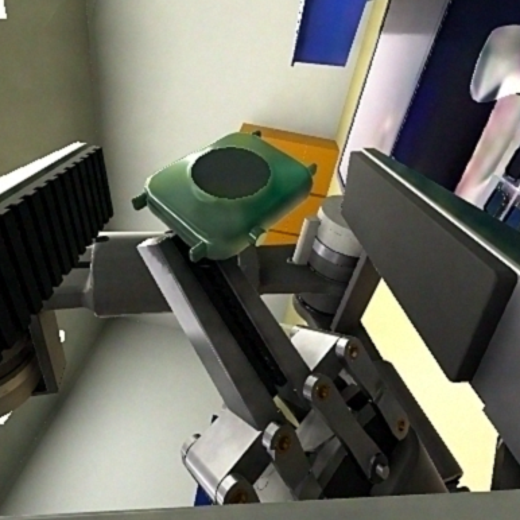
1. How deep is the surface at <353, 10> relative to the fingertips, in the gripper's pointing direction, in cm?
around 36.9 centimeters
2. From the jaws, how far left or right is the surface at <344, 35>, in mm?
right: 138 millimeters
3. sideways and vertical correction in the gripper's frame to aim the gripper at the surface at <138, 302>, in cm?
left: 9.2 centimeters and down: 16.4 centimeters
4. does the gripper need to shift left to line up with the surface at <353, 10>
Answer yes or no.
no
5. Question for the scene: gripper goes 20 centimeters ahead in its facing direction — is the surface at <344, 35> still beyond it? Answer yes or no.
yes
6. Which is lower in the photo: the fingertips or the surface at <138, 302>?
the surface at <138, 302>
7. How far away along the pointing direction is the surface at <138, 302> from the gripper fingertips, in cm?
around 14.3 centimeters
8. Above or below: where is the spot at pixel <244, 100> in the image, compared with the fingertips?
above
